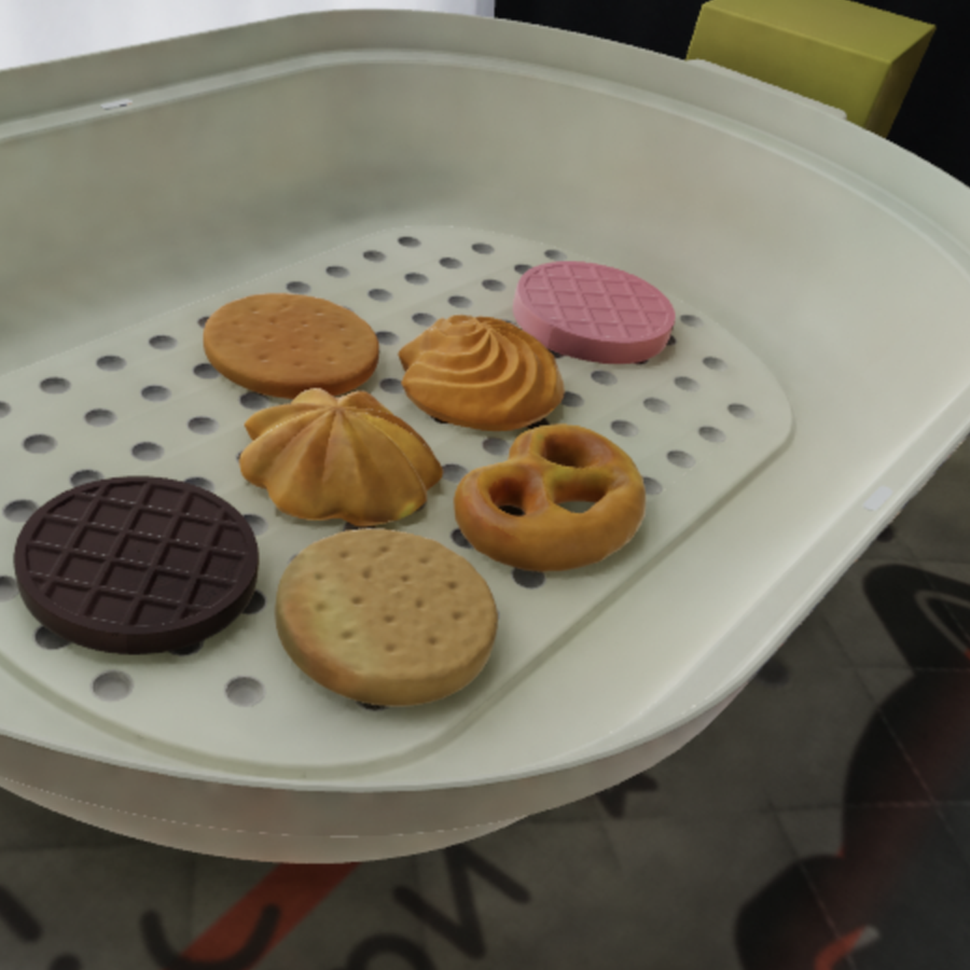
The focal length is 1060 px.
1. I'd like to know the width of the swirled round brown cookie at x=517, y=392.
3.8 centimeters.
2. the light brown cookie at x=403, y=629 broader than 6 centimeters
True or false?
False.
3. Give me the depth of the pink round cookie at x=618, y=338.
27.8 centimeters.
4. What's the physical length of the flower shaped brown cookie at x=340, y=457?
4.2 centimeters.
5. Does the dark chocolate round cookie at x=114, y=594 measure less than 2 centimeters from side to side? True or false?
False.
